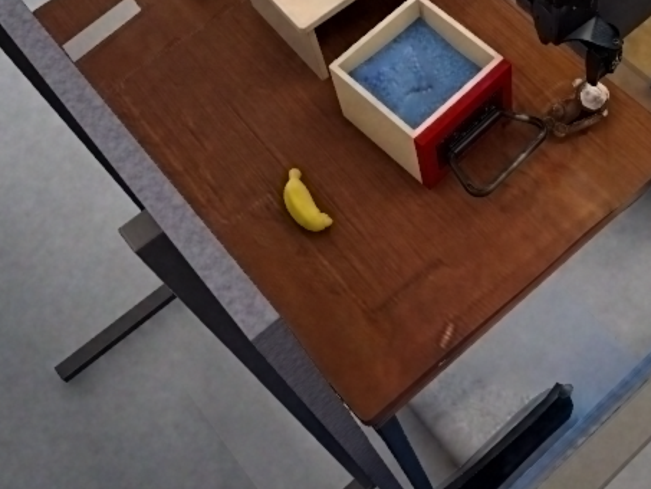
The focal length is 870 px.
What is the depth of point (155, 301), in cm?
154.1
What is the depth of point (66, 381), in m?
1.498
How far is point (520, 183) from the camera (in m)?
0.817
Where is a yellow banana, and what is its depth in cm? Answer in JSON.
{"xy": [308, 210], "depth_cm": 79.5}
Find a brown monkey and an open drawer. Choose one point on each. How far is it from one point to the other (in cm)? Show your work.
Brown monkey: at (568, 114), depth ≈ 82.9 cm
Open drawer: at (473, 121), depth ≈ 79.0 cm
Difference in the image plane ≈ 9.2 cm
Depth difference = 82.9 - 79.0 = 3.9 cm
Straight-line distance = sqrt(difference in the image plane^2 + depth difference^2) = sqrt(9.2^2 + 3.9^2) = 10.0 cm
